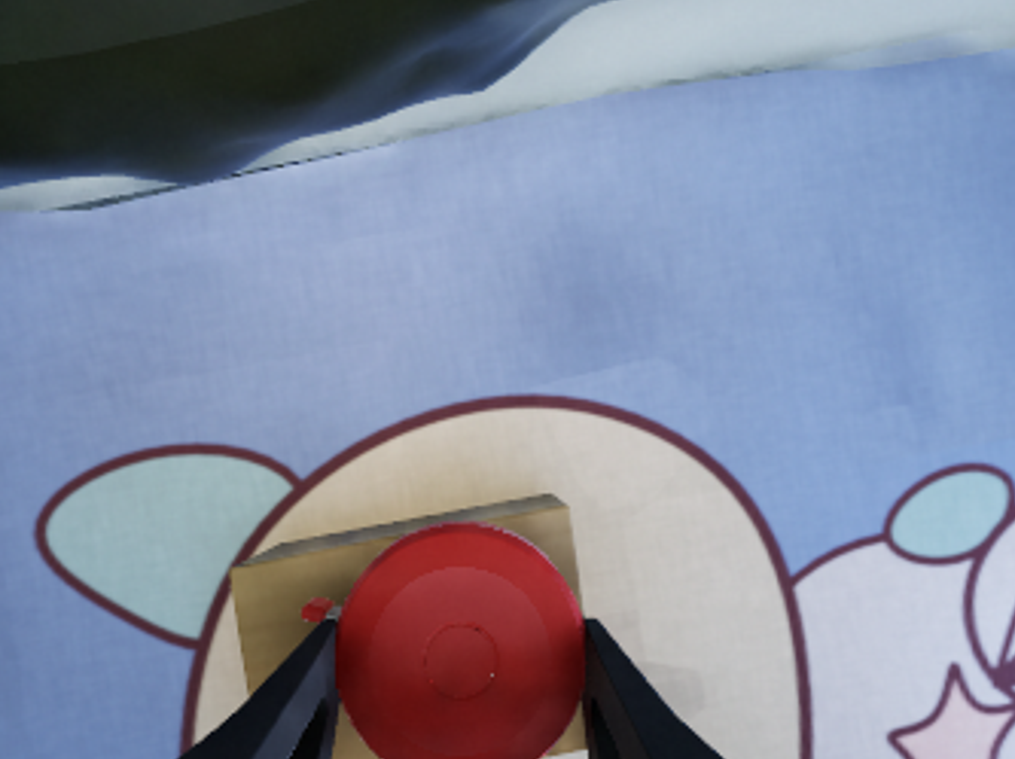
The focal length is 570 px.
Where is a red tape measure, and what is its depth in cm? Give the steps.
Position in the image: (419, 681)
Edges: (344, 713), (575, 597)
Span in pixels = sqrt((575 - 344)^2 + (713 - 597)^2) = 258 px
True span: about 5.1 cm
Distance from the camera = focal length * true span / span in pixels = 570 * 5.1 / 258 = 11.3 cm
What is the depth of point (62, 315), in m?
0.17
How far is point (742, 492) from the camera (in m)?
0.18
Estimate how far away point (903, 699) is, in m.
0.18
